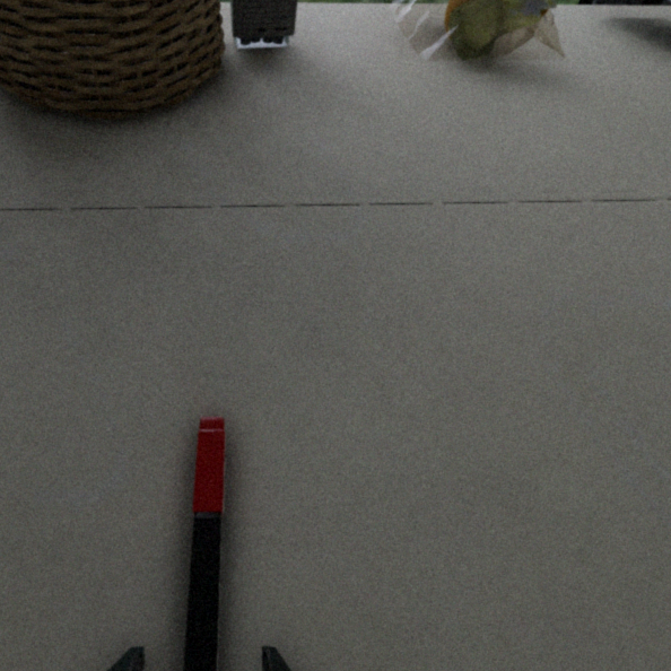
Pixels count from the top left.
- How far away does pixel (201, 564) sit from the point where this was shot (cm)? Tell me briefly.
- Close to 13.1 centimeters.
- closest to cam between the wicker basket at (139, 26) and the clear bag at (511, 15)? Answer in a sentence.
- That's the wicker basket.
- In this picture, how far from the camera is the red marker cap at (203, 498) (cm)? Tell me briefly.
- 14.1 centimeters.
- Tell me which of pixel (200, 17) and pixel (69, 77) is more distant from the lens. Answer in a sentence.
- Pixel (200, 17) is deeper.
